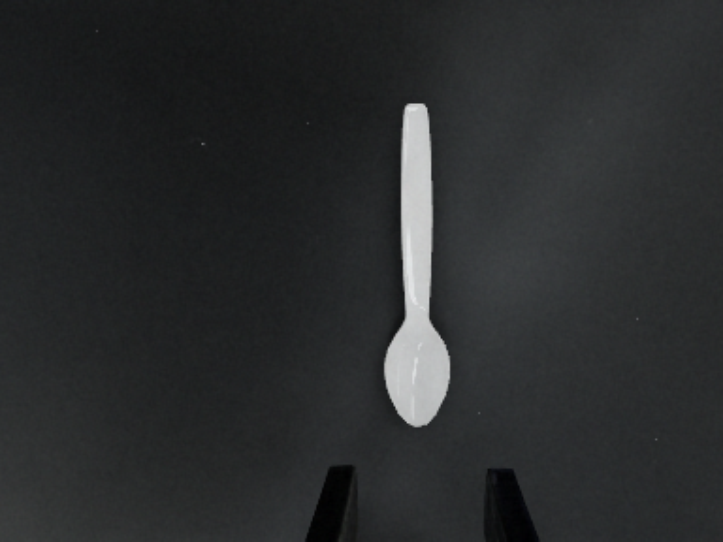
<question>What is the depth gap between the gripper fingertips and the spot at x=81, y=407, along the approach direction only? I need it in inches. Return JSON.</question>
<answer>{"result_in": 3.2}</answer>
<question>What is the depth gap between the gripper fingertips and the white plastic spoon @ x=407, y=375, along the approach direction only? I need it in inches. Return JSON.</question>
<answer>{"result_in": 2.9}</answer>
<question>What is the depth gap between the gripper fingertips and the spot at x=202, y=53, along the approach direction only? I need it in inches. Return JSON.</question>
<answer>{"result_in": 2.6}</answer>
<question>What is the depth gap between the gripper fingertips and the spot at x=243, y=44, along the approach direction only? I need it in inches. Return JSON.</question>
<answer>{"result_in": 2.6}</answer>
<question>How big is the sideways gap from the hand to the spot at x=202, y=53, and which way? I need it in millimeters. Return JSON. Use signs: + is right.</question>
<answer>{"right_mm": -84}</answer>
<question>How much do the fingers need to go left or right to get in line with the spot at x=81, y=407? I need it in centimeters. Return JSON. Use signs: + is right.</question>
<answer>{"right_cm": -18.2}</answer>
